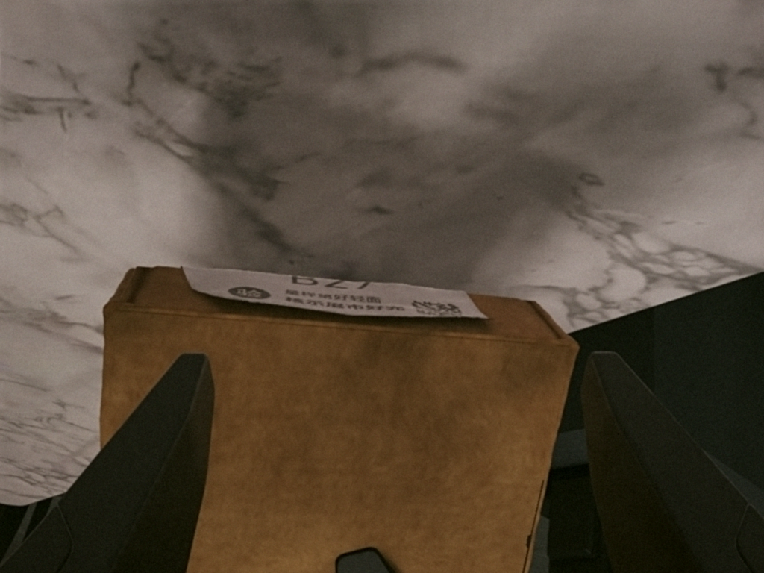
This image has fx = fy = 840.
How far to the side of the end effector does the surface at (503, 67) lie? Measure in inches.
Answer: 1.2 in to the right
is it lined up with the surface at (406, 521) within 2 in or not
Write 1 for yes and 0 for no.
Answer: 0
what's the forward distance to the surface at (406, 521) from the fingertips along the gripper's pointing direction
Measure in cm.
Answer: 2.4 cm
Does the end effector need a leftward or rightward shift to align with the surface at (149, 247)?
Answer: left
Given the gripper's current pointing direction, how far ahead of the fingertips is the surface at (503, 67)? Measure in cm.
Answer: 10.9 cm
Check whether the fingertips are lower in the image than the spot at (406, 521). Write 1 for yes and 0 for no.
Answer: 0
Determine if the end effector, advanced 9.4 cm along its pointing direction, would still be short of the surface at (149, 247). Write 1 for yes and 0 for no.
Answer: 1
